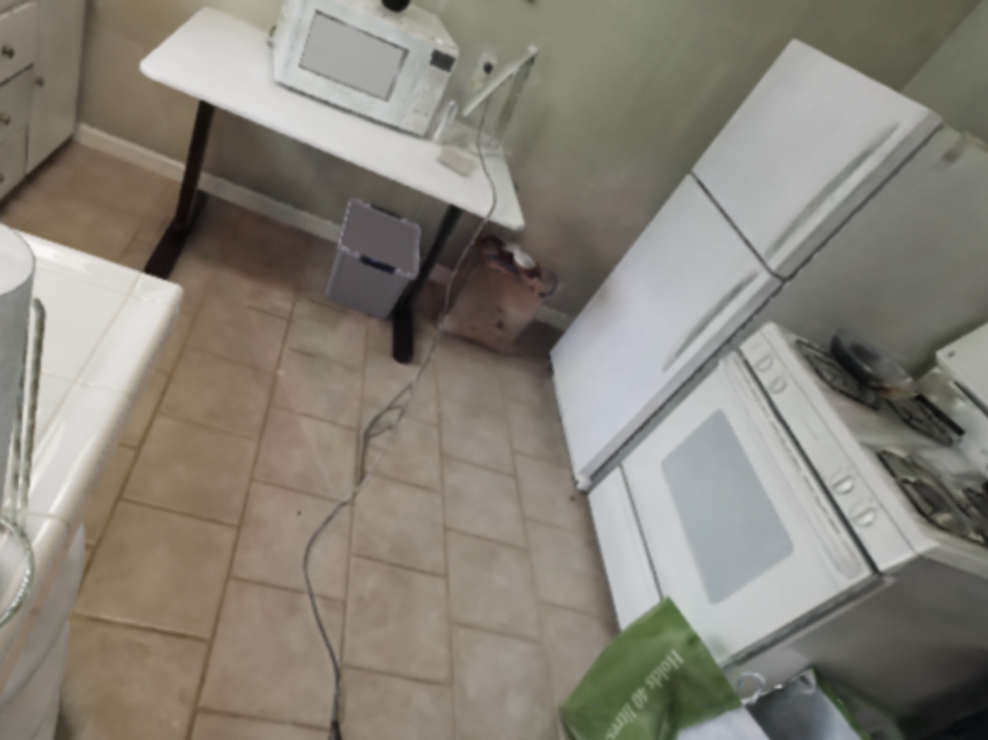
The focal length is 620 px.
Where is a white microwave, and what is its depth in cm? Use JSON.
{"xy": [392, 56], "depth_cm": 194.7}
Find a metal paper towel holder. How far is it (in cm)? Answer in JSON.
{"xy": [30, 425], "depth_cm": 41.8}
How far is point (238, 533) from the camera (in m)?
1.624
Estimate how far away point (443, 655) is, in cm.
162.2
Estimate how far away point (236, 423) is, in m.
1.879
